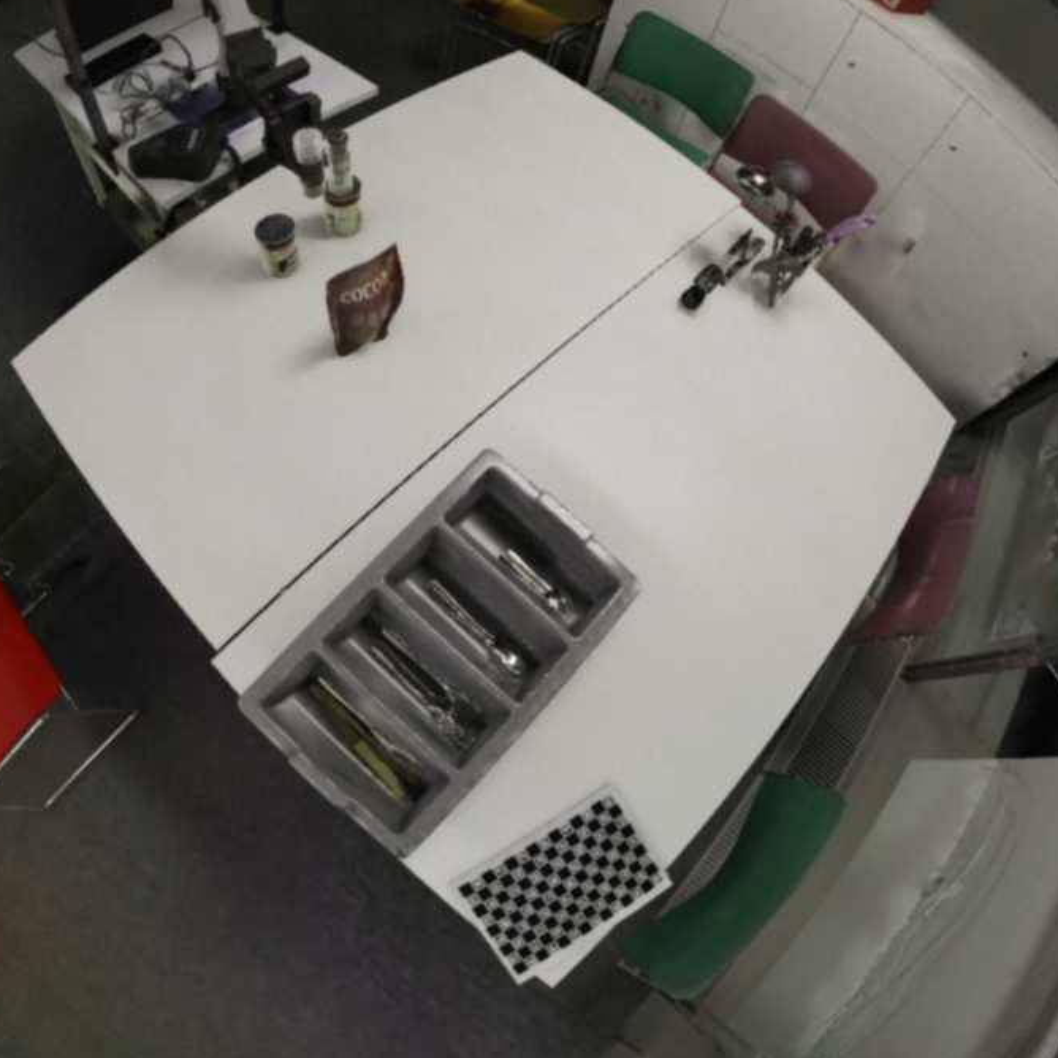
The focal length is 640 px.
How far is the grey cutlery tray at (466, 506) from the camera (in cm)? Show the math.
True span ≈ 52.7 cm
Edges: (314, 786), (571, 514)
Apparent span = √((571 − 314)² + (786 − 514)²) = 374 px
Depth = focal length × true span / apparent span = 640 × 52.7 / 374 = 90.2 cm
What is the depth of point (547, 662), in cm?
92.9
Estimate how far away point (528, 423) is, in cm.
108.4
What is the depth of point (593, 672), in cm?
98.0
